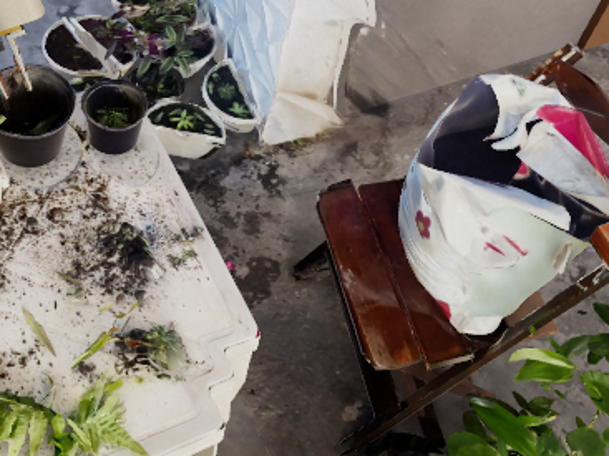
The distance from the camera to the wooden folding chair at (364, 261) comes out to 189 cm.
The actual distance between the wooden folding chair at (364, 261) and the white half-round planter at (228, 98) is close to 77 cm.
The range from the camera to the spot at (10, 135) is 143 cm.
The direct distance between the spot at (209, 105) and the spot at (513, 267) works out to 101 cm.
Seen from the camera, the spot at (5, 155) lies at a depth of 151 cm.
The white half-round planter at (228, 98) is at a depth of 247 cm.
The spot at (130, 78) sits 245 cm from the camera.
